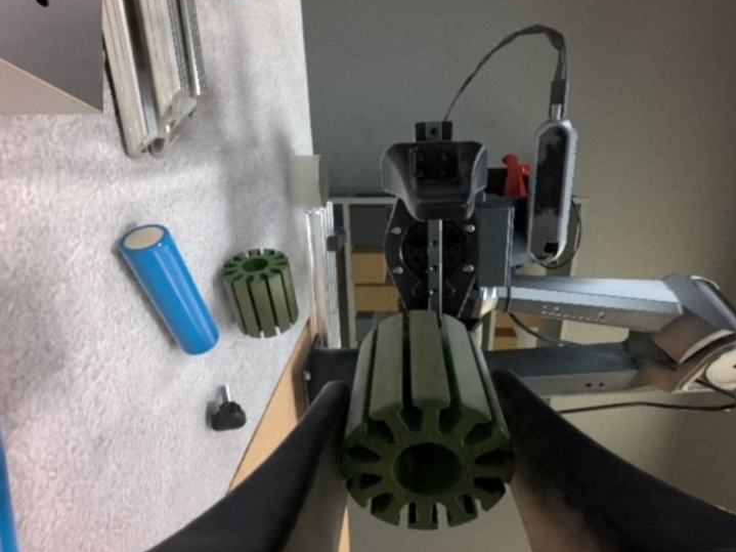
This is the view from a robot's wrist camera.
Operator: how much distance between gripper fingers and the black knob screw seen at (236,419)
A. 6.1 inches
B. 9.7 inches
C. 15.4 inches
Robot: A. 6.1 inches
